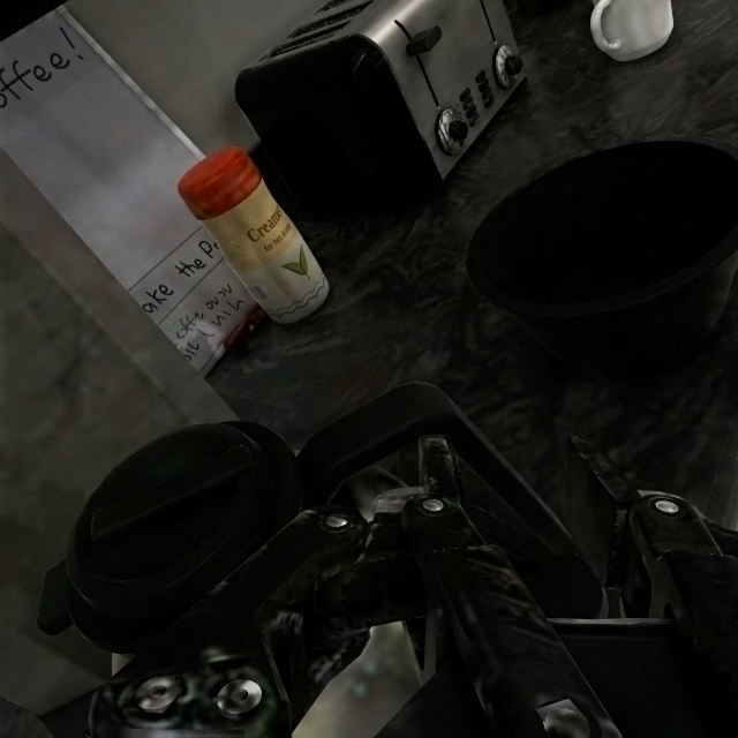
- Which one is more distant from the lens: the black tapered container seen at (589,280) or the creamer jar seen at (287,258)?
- the creamer jar
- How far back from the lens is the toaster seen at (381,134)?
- roughly 660 mm
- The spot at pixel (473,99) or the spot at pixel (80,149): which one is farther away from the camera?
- the spot at pixel (473,99)
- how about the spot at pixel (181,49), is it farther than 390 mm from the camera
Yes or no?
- yes
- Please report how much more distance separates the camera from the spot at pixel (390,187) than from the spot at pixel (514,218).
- roughly 234 mm
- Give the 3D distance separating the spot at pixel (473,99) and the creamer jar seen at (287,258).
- roughly 302 mm
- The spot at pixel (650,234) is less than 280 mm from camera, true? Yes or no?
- no
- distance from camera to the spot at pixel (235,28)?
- roughly 788 mm
